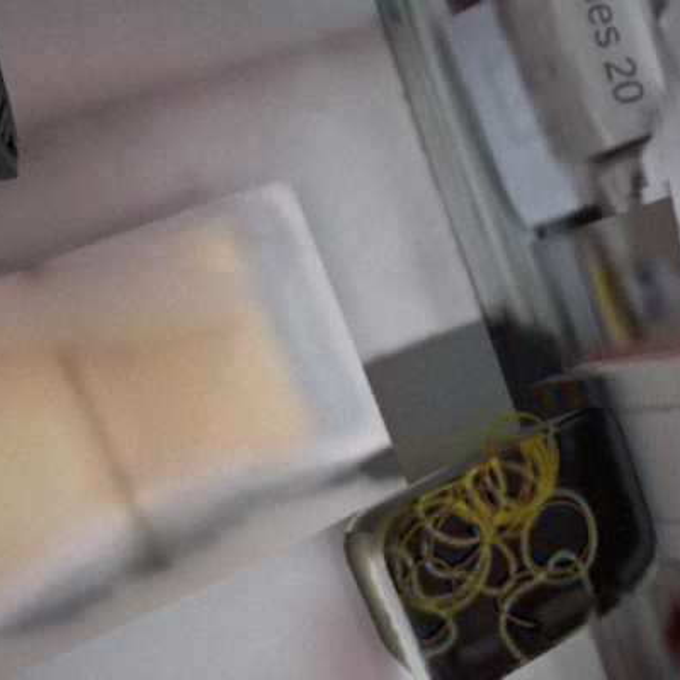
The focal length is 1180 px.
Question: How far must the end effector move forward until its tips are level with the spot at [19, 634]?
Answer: 0.080 metres

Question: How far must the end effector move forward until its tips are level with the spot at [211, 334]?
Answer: 0.107 metres

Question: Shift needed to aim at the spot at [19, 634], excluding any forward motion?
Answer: 0.041 metres left / 0.036 metres down

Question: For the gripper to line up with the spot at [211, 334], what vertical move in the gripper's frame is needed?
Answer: 0.039 metres up

